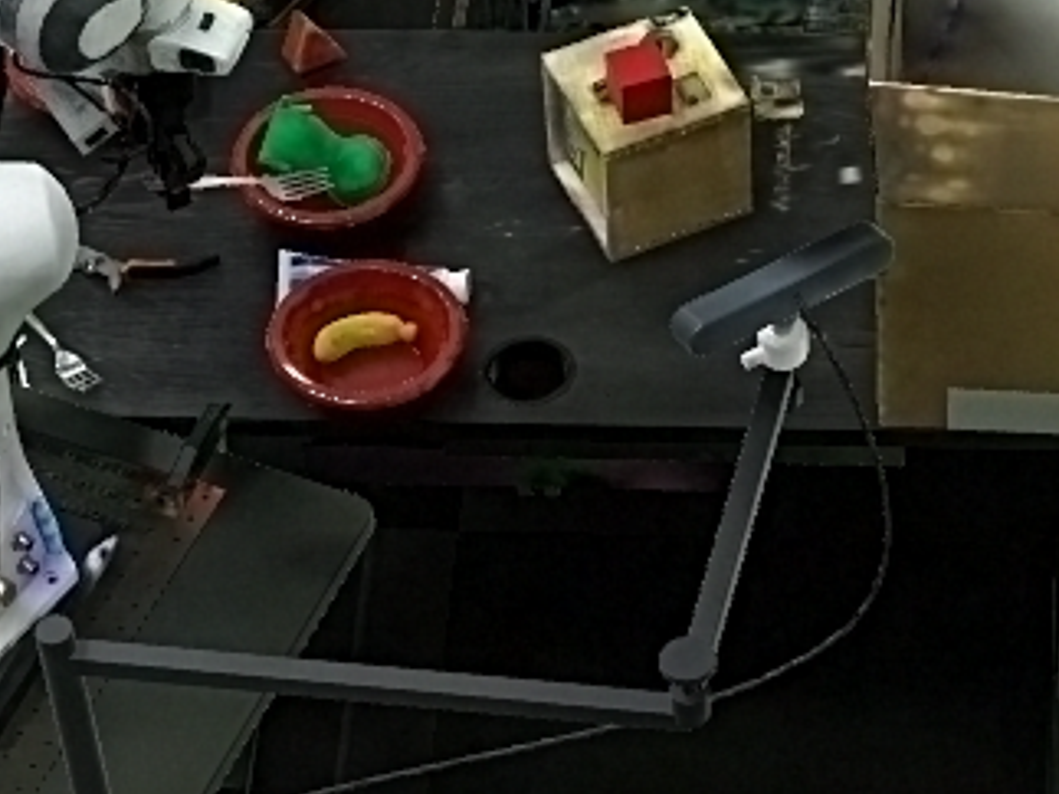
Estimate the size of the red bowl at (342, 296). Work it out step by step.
Real span: about 17.4 cm
Edge pixels: (268, 334), (464, 334)
Span in pixels = 464 - 268 = 196 px
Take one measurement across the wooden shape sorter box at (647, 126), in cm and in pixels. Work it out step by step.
Real span: about 19.5 cm
Edge pixels: (613, 30), (686, 235)
Span in pixels = sqrt((686 - 613)^2 + (235 - 30)^2) = 218 px
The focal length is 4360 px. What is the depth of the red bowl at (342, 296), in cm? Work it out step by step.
Depth = focal length * real span / span in pixels = 4360 * 17.4 / 196 = 387.1 cm
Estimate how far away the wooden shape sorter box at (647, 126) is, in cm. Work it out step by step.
Depth = focal length * real span / span in pixels = 4360 * 19.5 / 218 = 390.0 cm
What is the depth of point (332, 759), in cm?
456.4
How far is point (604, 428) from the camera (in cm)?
384.8
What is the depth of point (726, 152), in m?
3.909
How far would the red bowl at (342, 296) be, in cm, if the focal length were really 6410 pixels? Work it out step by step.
Depth = focal length * real span / span in pixels = 6410 * 17.4 / 196 = 569.1 cm
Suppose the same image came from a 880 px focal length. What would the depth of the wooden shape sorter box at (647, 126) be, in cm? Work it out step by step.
Depth = focal length * real span / span in pixels = 880 * 19.5 / 218 = 78.7 cm
